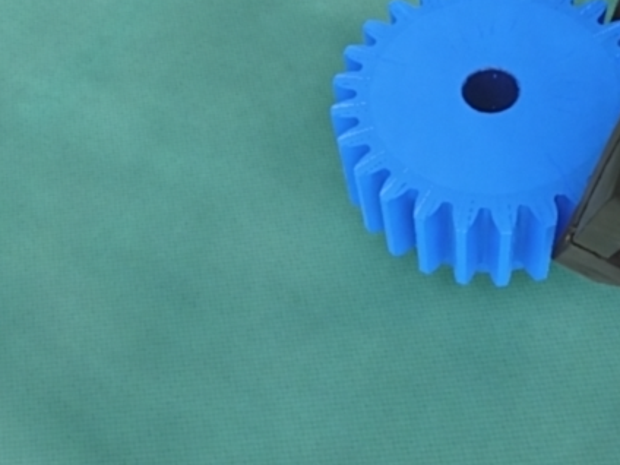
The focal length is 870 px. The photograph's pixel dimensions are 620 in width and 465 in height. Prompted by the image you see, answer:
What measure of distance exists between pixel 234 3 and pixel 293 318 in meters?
0.127

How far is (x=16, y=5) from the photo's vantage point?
33.0 centimetres

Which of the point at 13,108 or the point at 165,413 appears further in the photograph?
the point at 13,108

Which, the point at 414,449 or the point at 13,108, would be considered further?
the point at 13,108

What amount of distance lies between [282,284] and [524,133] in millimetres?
87

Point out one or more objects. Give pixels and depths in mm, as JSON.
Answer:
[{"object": "blue gear", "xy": [467, 171], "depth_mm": 208}]

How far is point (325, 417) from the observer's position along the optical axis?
23.8 cm

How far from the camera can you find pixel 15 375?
0.841ft

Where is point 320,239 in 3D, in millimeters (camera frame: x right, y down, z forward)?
(3, 2, 265)

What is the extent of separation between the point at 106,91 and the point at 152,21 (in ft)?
0.112

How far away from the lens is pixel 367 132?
0.217 meters

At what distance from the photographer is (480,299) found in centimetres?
24.9

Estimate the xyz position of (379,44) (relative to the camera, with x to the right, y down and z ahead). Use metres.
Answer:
(0.018, -0.050, 0.230)

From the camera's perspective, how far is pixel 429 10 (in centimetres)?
23.2

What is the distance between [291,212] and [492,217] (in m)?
0.084

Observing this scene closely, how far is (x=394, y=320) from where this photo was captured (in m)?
0.249

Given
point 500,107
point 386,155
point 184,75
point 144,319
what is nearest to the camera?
point 386,155

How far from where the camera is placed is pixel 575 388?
0.234m
